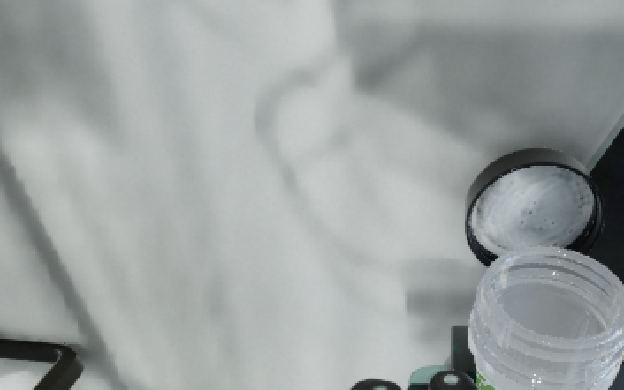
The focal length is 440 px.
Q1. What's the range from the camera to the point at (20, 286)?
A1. 9.4 inches.

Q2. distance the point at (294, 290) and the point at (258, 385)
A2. 3.1 inches.

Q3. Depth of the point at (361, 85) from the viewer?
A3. 5.9 inches.

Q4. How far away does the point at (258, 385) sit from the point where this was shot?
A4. 9.7 inches.

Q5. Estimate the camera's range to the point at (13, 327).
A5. 10.1 inches.

